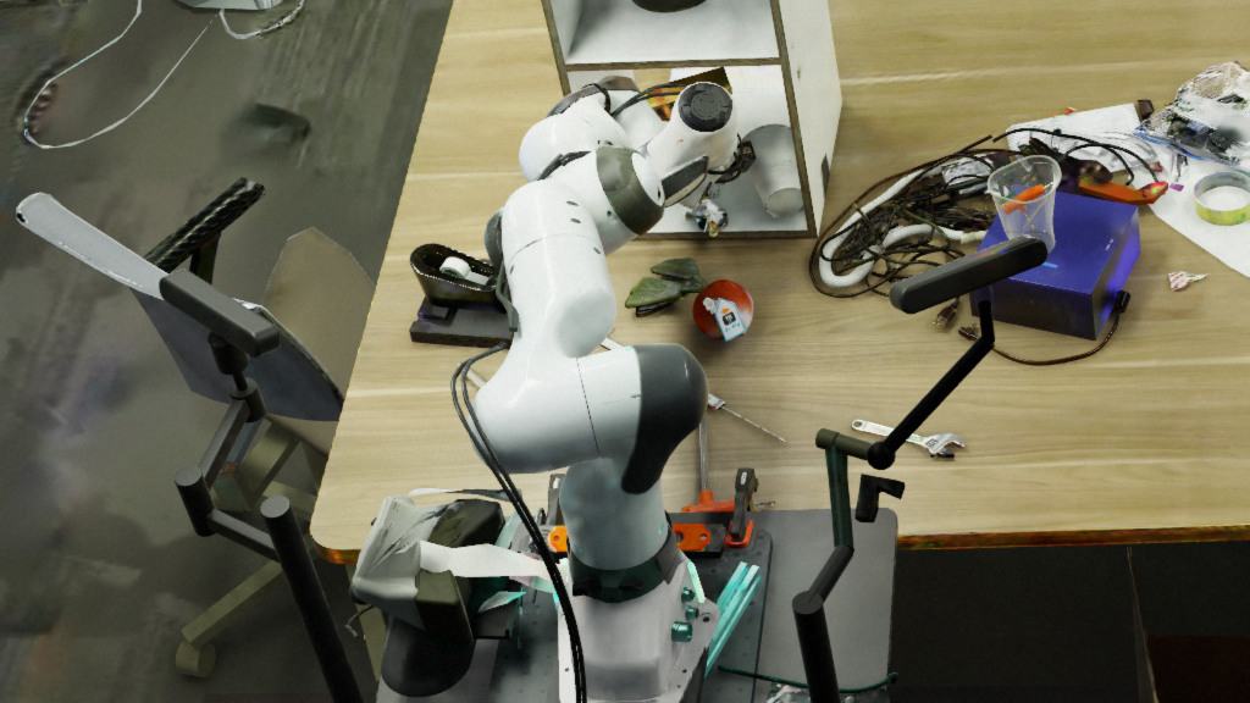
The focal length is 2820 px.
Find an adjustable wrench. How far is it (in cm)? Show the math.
Position in the image: (944, 442)
Opposite edges: (915, 444), (964, 444)
Size in pixels = 964 - 915 = 49 px
Actual size ≈ 6.1 cm
Depth = focal length * actual size / size in pixels = 2820 * 6.1 / 49 = 351.1 cm
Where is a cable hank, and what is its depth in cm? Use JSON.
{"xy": [872, 226], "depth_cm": 377.3}
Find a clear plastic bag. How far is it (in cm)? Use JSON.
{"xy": [1206, 105], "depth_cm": 386.3}
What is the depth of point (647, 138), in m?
3.565
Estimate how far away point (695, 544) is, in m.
3.295
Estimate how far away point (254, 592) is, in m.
4.388
